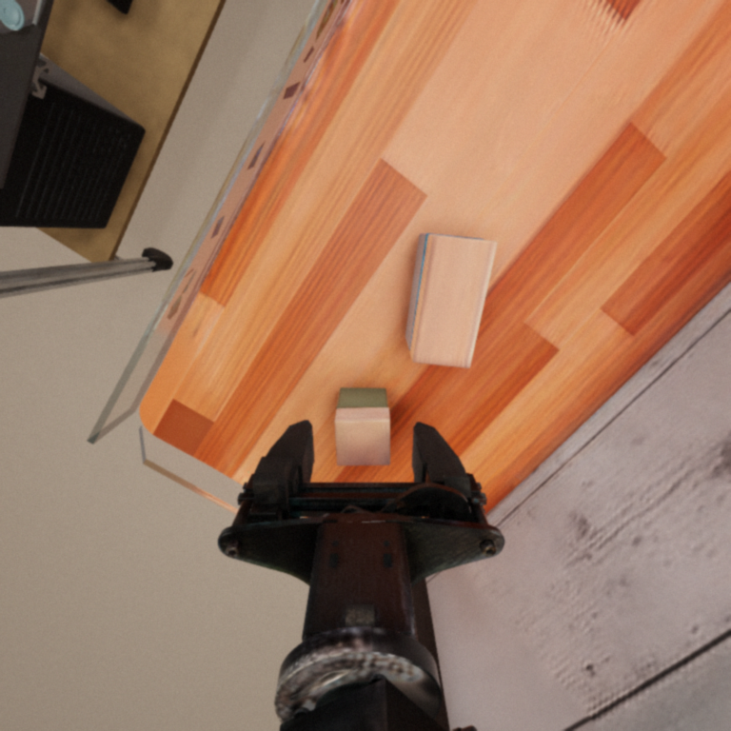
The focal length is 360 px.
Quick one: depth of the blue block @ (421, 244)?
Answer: The distance from the camera to the blue block @ (421, 244) is 18.4 centimeters.
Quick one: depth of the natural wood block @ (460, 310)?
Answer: The distance from the camera to the natural wood block @ (460, 310) is 16.7 centimeters.
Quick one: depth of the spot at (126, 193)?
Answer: The distance from the camera to the spot at (126, 193) is 52.6 centimeters.
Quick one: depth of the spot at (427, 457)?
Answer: The distance from the camera to the spot at (427, 457) is 15.4 centimeters.
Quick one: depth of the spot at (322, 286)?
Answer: The distance from the camera to the spot at (322, 286) is 20.7 centimeters.
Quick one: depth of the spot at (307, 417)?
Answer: The distance from the camera to the spot at (307, 417) is 23.7 centimeters.
